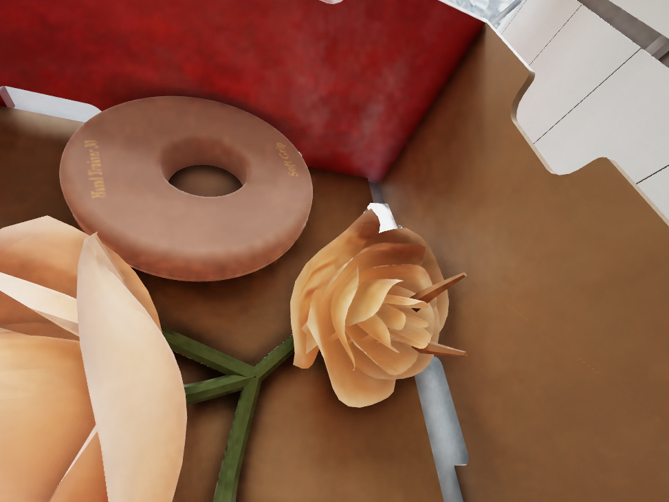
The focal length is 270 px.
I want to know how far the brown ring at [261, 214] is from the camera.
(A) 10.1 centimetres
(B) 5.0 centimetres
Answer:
(A)
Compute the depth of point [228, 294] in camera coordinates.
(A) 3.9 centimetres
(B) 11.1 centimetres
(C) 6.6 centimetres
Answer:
(B)
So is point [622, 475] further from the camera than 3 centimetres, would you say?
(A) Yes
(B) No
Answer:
(A)
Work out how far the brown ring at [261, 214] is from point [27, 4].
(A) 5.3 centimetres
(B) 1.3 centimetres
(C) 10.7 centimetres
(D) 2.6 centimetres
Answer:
(C)
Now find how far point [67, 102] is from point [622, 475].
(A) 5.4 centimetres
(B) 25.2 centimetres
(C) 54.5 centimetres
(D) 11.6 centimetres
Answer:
(B)
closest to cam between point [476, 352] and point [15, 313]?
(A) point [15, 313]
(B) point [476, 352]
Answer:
(A)
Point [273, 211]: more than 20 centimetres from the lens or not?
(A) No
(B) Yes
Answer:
(A)
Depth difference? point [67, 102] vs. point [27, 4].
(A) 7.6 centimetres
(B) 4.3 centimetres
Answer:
(B)
